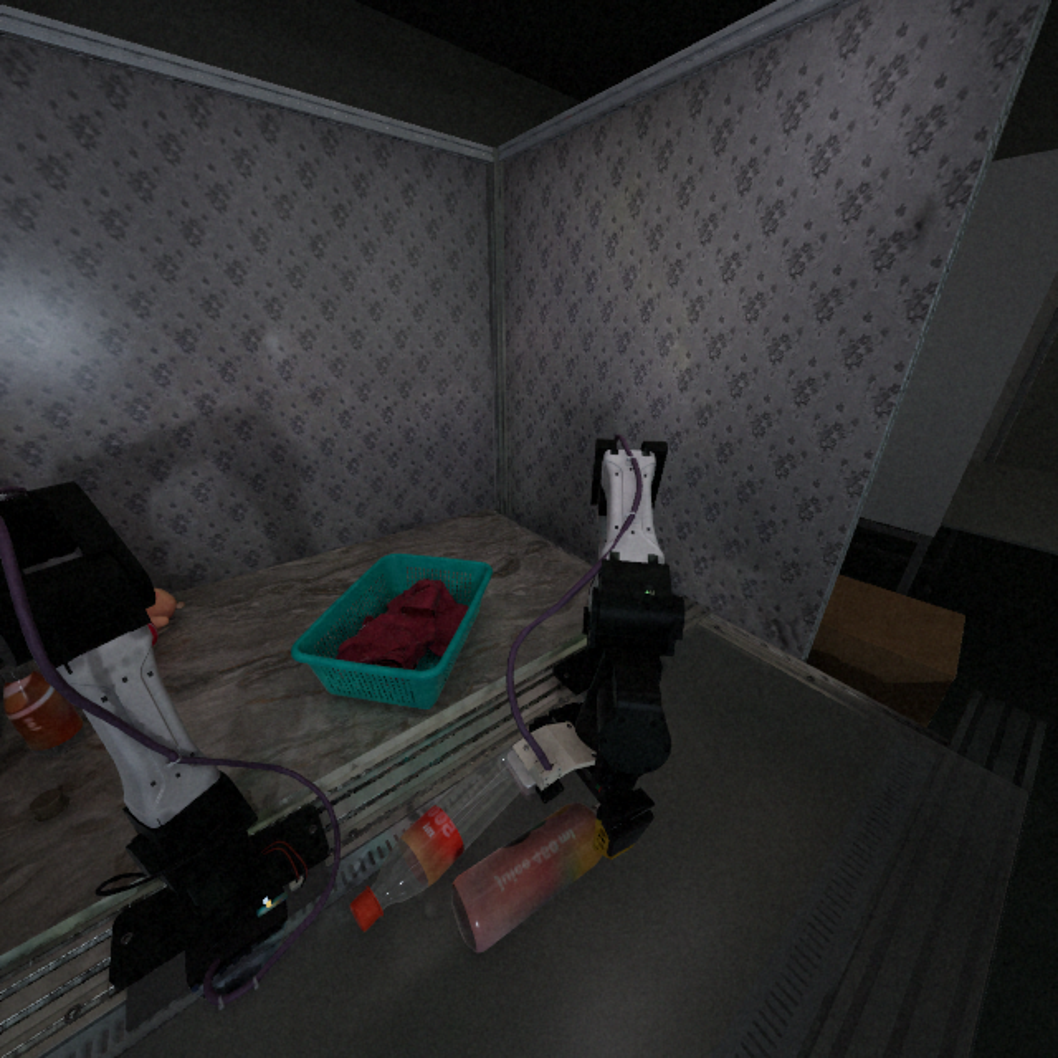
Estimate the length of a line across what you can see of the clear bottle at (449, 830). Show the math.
True size ≈ 6.0 cm
Opposite edges: (429, 810), (466, 847)
Size in pixels = sqrt((466 - 429)^2 + (847 - 810)^2) = 52 px
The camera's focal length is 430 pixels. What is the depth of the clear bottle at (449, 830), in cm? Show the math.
Depth = focal length * true size / size in pixels = 430 * 6.0 / 52 = 49.6 cm
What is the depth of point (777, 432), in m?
0.771
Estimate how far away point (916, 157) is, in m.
0.554
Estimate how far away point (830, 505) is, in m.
0.733
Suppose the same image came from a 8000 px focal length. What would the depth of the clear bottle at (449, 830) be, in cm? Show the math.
Depth = focal length * true size / size in pixels = 8000 * 6.0 / 52 = 923.1 cm
